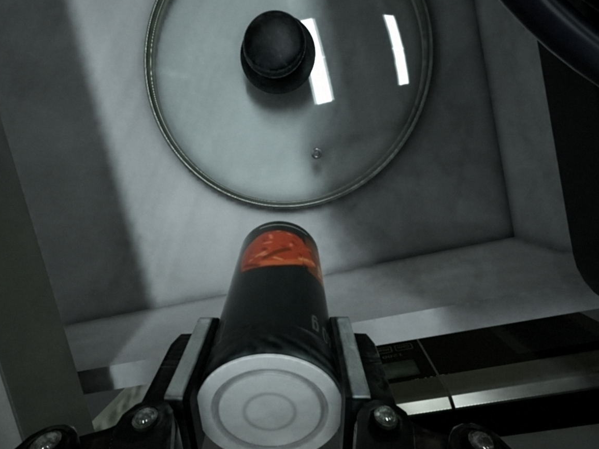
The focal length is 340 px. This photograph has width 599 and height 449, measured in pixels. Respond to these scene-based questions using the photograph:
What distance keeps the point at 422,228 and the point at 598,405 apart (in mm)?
181

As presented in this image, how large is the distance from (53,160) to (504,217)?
42.3 centimetres

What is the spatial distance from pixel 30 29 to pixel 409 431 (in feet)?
1.419

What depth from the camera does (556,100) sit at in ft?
0.302

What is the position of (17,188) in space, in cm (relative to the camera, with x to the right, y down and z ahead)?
(-14.0, -1.8, 16.7)

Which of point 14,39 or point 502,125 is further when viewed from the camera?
point 14,39

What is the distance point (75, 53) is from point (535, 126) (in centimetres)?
39.2

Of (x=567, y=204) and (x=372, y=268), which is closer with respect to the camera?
(x=567, y=204)

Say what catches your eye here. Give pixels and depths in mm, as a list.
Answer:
- small black spice jar (292,297): 110 mm

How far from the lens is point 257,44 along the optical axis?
0.802ft

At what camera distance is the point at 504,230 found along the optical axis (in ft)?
0.997

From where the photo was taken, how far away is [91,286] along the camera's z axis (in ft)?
1.120

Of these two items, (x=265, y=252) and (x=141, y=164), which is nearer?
(x=265, y=252)

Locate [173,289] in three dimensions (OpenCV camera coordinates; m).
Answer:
(-0.124, 0.064, 0.335)

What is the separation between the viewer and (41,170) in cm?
33.1

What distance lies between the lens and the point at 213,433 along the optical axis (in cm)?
9.5

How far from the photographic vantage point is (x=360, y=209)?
0.312 m

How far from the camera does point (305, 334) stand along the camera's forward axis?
9.6cm
